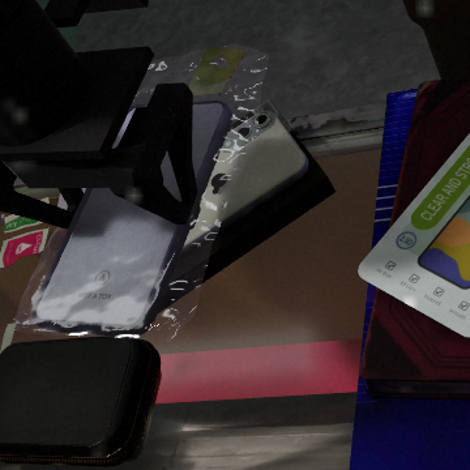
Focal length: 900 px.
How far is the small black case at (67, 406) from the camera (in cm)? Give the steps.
Real span ≈ 7.9 cm
Opposite edges: (66, 464), (70, 338)
Apparent span = √((70 − 66)² + (464 − 338)²) = 126 px
Depth = focal length × real span / apparent span = 900 × 7.9 / 126 = 56.4 cm
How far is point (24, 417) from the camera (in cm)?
54.7
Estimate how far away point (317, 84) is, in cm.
231.4
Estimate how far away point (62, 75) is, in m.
0.41
